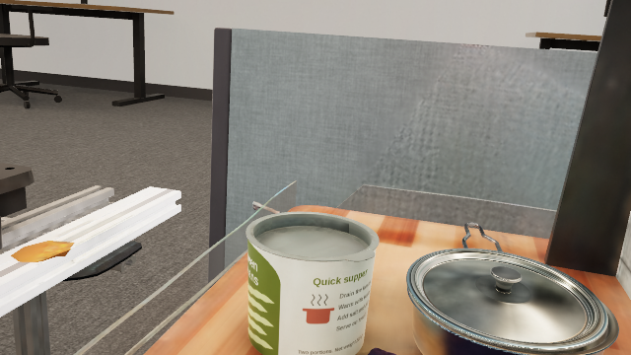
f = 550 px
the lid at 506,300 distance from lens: 26.2 centimeters.
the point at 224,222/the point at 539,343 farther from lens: The point at 224,222.
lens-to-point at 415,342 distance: 27.0 centimeters.
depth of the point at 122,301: 135.0 centimeters.
